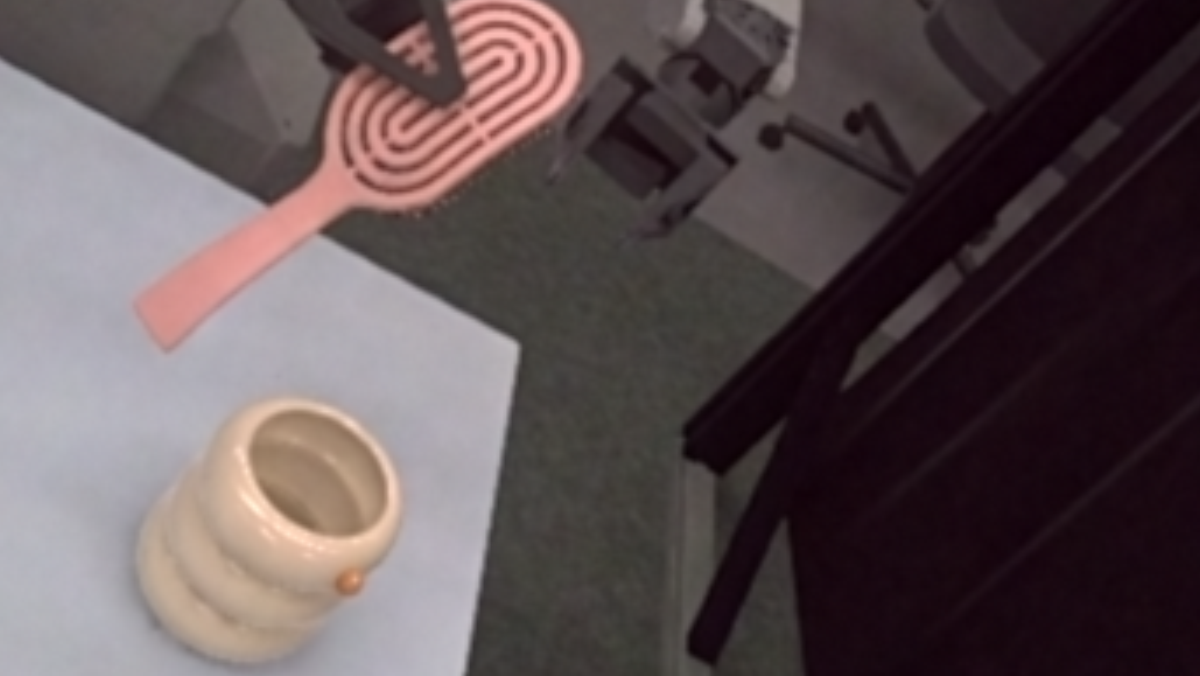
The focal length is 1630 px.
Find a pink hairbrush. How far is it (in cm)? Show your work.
Position in the image: (180, 288)
Endpoints: (137, 315), (565, 24)
Apparent size = sqrt((565 - 137)^2 + (315 - 24)^2) = 518 px
Actual size ≈ 22.4 cm
Depth = focal length * actual size / apparent size = 1630 * 22.4 / 518 = 70.5 cm
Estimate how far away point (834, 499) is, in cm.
222.4
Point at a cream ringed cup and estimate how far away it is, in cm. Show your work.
Position in the image: (239, 583)
Endpoints: (189, 464), (349, 595)
Apparent size = sqrt((349 - 189)^2 + (595 - 464)^2) = 207 px
Actual size ≈ 10.7 cm
Depth = focal length * actual size / apparent size = 1630 * 10.7 / 207 = 84.3 cm
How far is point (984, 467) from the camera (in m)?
1.979
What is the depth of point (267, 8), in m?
1.682
